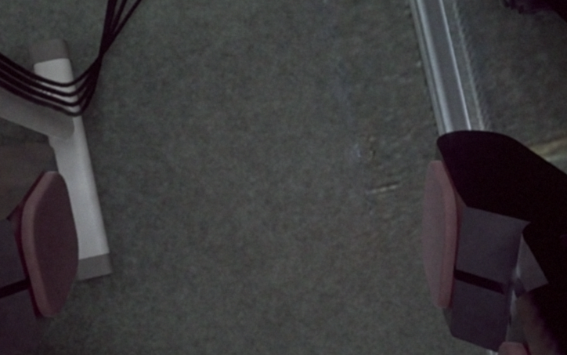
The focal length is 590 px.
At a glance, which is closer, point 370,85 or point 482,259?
point 482,259

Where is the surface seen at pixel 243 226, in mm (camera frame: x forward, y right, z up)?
(1074, -74, -89)

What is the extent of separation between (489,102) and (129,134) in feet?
2.214

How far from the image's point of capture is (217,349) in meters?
1.058

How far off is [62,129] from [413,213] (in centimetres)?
63.5

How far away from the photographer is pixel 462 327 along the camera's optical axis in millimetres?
130

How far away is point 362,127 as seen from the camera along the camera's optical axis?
3.604 ft

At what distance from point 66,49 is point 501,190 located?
103.9 cm

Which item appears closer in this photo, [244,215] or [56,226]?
[56,226]

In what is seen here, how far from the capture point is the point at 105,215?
1058 millimetres

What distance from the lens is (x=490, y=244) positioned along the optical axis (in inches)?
4.67

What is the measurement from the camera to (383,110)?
3.619 ft

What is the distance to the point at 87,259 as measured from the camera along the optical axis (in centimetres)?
101.5

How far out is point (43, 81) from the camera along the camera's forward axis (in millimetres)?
817

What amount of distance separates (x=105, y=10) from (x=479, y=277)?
107.1cm

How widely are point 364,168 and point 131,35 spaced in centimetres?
49.4

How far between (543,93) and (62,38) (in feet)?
2.969

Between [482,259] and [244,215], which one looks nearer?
[482,259]

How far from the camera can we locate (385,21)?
1113mm

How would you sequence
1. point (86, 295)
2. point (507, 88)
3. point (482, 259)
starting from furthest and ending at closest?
point (507, 88)
point (86, 295)
point (482, 259)

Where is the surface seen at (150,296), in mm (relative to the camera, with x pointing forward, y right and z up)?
(1055, -238, -214)

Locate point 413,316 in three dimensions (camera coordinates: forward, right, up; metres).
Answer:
(1.086, 0.240, -0.256)

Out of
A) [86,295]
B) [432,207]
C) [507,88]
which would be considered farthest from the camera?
[507,88]
